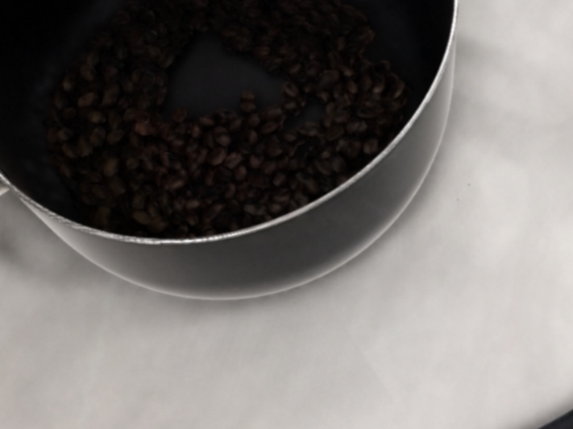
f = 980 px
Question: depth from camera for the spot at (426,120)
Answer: Approximately 436 millimeters.

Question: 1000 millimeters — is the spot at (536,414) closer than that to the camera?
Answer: Yes.

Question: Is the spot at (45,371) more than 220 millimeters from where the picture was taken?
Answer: Yes.

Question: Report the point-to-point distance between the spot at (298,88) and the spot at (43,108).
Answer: Approximately 147 millimeters.

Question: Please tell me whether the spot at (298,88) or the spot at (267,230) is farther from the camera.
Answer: The spot at (298,88).

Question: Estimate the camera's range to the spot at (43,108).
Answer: Approximately 560 millimeters.

